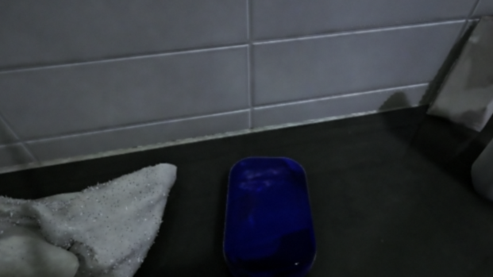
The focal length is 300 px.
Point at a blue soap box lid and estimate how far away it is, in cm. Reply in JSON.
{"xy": [279, 220], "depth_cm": 23.1}
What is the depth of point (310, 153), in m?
0.326
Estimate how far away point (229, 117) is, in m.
0.327
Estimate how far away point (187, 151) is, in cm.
32.7
